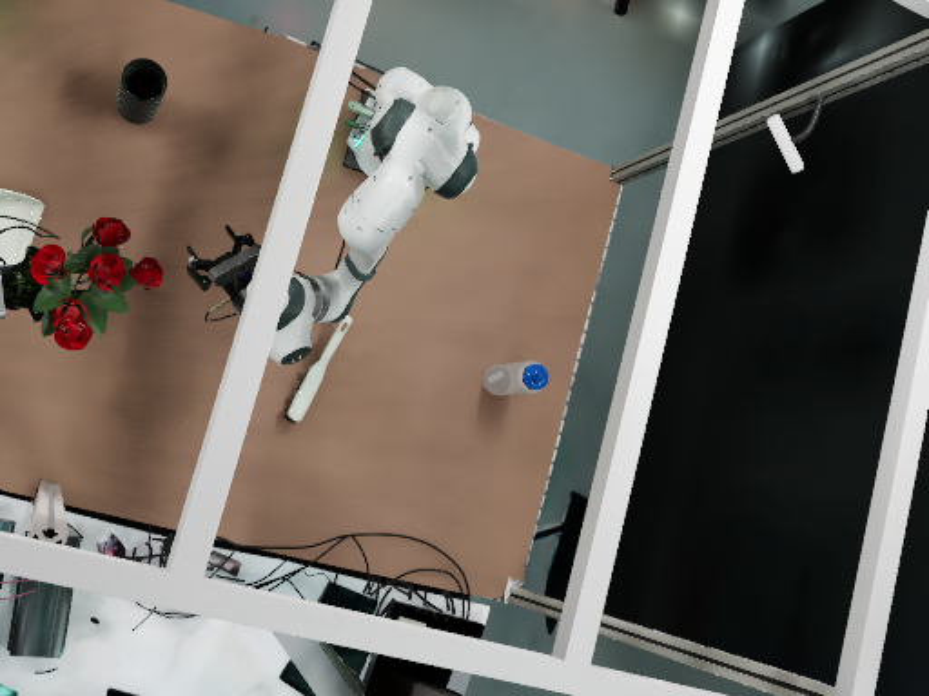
Question: Teleop here, how wide is the dark vase so I can set the jaws?
Answer: My estimate is 0.09 m.

Question: Say the depth of the clear water bottle.
Answer: Somewhere near 2.64 m.

